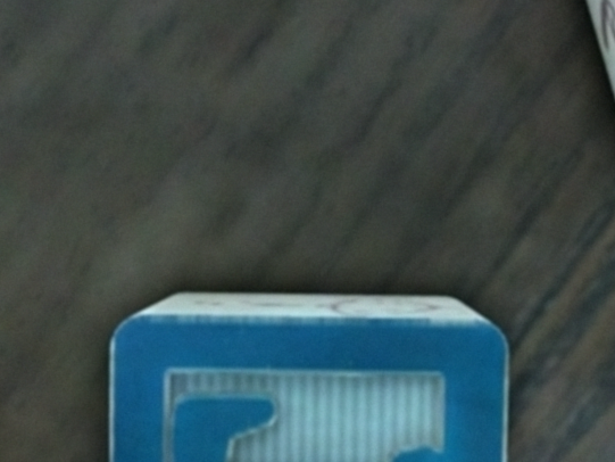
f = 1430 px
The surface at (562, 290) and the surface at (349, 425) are 0.04 metres apart.
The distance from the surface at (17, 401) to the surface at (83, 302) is 0.01 metres.
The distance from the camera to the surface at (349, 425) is 0.11 metres.
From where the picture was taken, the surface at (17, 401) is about 0.14 metres away.
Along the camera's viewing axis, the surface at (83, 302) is 0.14 metres out.
